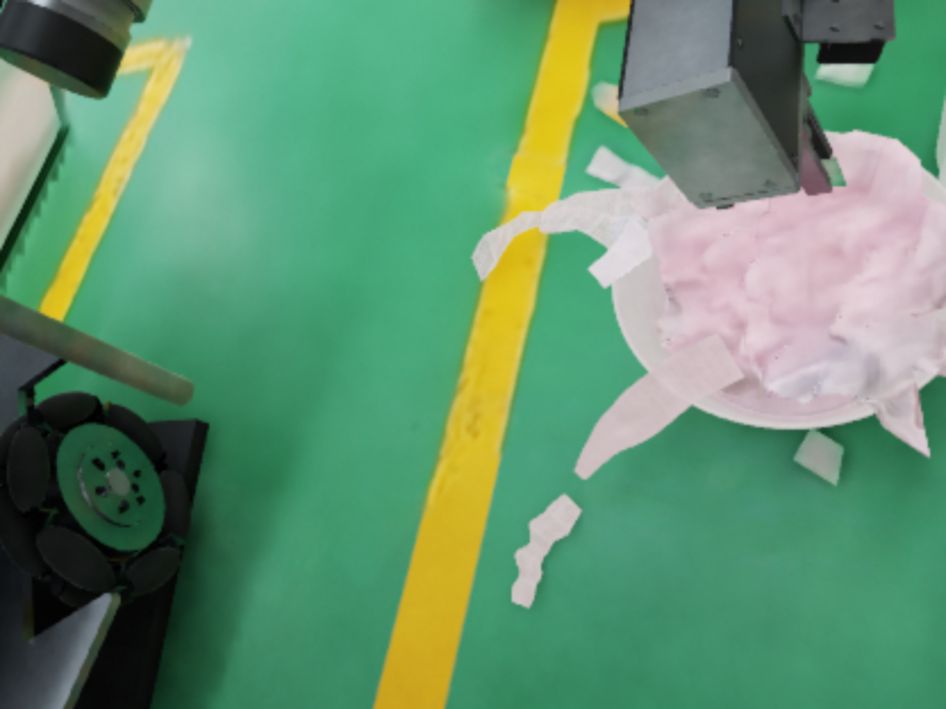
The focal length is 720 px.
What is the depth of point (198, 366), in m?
0.732
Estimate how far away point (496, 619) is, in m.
0.493
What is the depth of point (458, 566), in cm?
52.1
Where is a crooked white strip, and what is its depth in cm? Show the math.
Location: (524, 591)
Edge pixels: (511, 597), (567, 495)
Span in pixels = sqrt((567 - 511)**2 + (597 - 495)**2) = 116 px
Real span ~ 7.9 cm
Distance from the camera = focal length * real span / span in pixels = 720 * 7.9 / 116 = 49.0 cm
